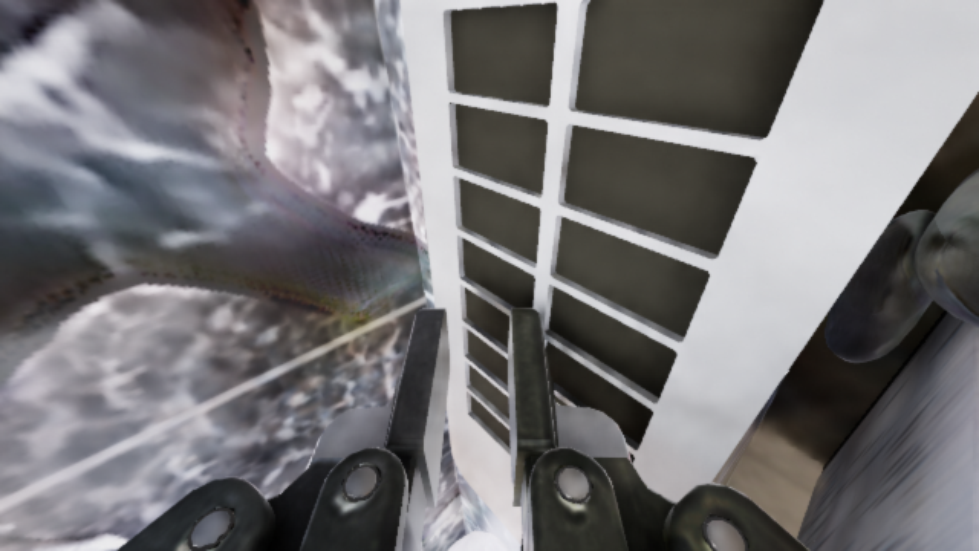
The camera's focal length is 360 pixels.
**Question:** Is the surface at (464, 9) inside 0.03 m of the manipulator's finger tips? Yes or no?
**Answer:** No.

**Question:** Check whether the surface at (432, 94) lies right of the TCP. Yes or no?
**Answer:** No.

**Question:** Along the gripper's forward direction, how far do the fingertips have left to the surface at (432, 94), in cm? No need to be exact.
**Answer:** 3 cm.

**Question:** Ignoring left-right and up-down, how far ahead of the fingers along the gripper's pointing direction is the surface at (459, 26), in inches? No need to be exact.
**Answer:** 1 in.

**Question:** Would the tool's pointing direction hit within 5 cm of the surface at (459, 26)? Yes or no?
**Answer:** No.

